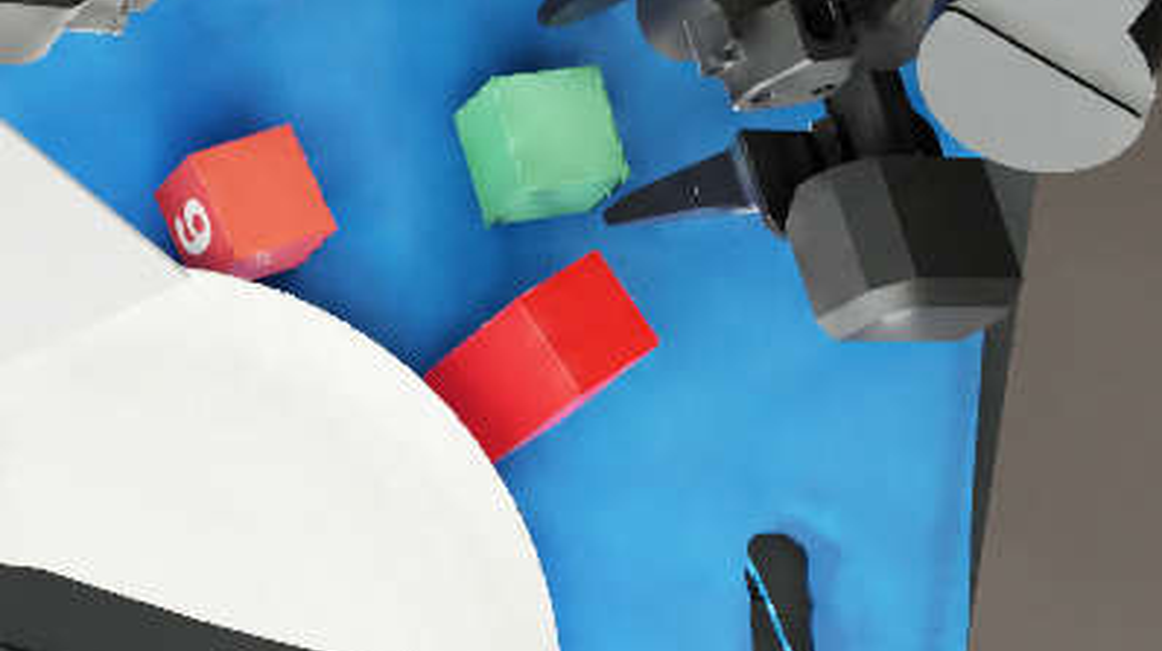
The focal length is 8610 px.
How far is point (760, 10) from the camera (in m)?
2.097
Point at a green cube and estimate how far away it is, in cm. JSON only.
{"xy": [538, 170], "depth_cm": 221.8}
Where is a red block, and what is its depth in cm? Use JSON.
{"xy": [529, 378], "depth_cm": 217.5}
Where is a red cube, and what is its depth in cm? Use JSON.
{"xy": [264, 188], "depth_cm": 217.9}
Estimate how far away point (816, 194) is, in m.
2.140
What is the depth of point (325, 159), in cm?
222.1
